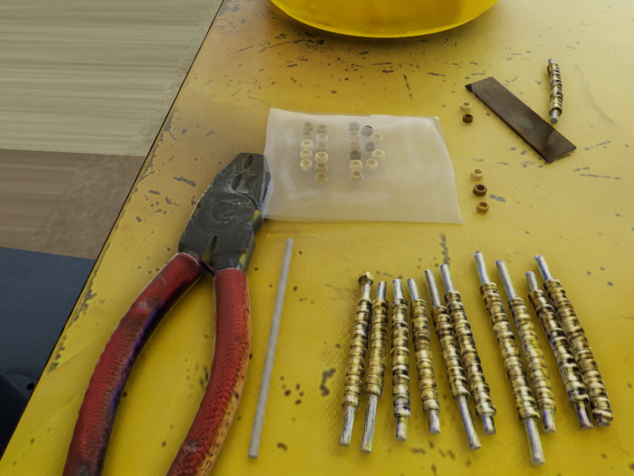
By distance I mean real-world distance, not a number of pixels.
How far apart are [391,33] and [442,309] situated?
0.226 metres

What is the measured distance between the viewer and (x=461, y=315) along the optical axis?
0.199 meters

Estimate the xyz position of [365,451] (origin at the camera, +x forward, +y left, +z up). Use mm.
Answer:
(168, -16, -71)

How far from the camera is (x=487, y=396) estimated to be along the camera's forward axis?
0.177 m

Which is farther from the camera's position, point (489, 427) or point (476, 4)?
point (476, 4)

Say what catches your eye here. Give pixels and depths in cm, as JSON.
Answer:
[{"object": "finished ringed rod", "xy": [401, 313], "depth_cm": 20.0}, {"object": "red handled pliers", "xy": [220, 255], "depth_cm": 21.5}]

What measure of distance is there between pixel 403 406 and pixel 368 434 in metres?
0.015

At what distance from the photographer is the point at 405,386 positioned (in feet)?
0.590

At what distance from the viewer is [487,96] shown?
0.304 m

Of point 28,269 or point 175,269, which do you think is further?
point 28,269

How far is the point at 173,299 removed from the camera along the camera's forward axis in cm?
20.4

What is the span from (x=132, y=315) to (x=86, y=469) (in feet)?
0.181

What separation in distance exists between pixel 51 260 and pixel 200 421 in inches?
18.28

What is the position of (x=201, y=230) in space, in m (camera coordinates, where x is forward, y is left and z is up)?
(0.225, 0.051, 0.003)

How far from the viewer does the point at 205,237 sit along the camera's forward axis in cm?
22.2

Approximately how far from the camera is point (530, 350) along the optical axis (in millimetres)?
189

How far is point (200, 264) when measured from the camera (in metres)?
0.215

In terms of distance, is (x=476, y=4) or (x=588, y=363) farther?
(x=476, y=4)
